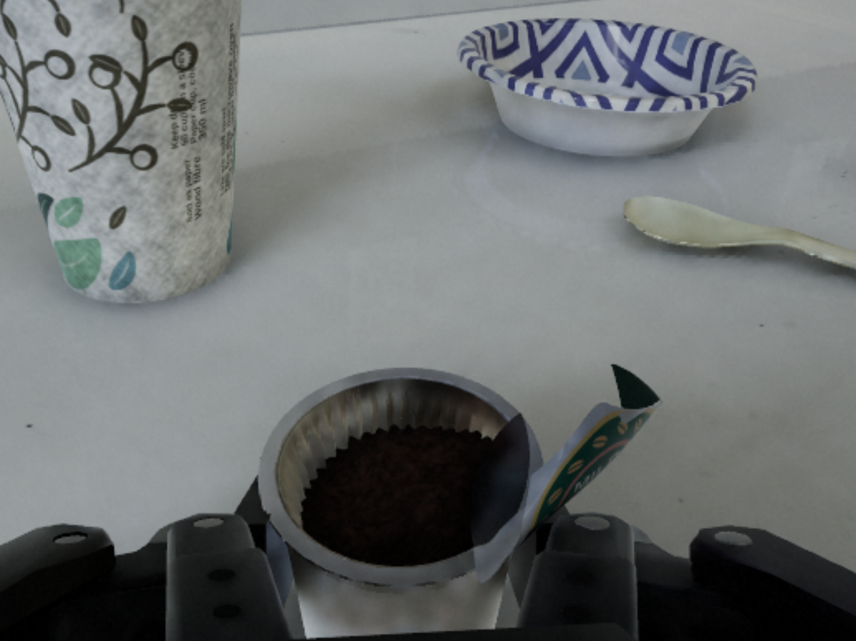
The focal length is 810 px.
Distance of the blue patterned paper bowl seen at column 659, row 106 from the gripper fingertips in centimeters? 24.8 cm
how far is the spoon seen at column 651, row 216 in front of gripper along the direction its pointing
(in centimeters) 16.3 cm
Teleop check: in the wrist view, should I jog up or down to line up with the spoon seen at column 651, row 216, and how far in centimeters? 6.5 cm up
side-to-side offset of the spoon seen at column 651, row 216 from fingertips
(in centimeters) 10.3 cm right
